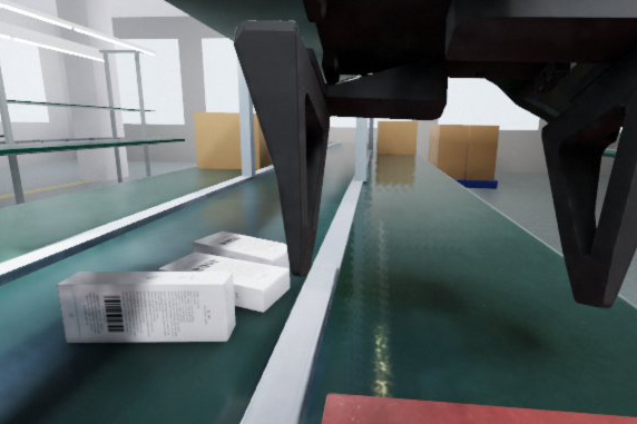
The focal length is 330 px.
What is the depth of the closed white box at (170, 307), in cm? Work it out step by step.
True span ~ 16.2 cm
Opposite edges: (60, 307), (234, 307)
Span in pixels = 234 - 60 = 174 px
Depth = focal length * true span / span in pixels = 330 * 16.2 / 174 = 30.7 cm
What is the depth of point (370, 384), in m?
0.274
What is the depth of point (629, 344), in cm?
33.1
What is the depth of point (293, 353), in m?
0.299
